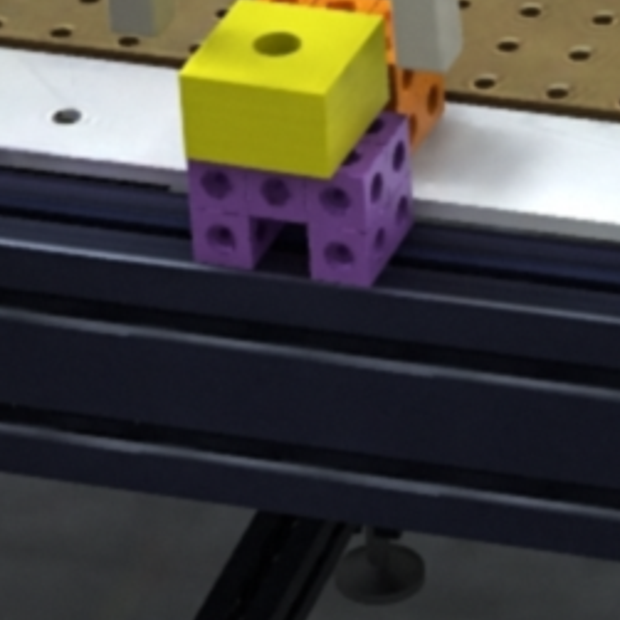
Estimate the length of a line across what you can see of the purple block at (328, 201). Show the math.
True span ~ 7.1 cm
Endpoints: (190, 213), (412, 195)
Span in pixels = sqrt((412 - 190)**2 + (213 - 195)**2) = 223 px
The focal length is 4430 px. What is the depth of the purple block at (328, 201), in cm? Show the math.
Distance from the camera = focal length * true span / span in pixels = 4430 * 7.1 / 223 = 141.0 cm
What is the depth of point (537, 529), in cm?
140.3
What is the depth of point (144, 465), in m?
1.440
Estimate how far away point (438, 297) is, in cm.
137.3
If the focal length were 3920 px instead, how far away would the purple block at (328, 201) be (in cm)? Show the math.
Distance from the camera = focal length * true span / span in pixels = 3920 * 7.1 / 223 = 124.8 cm
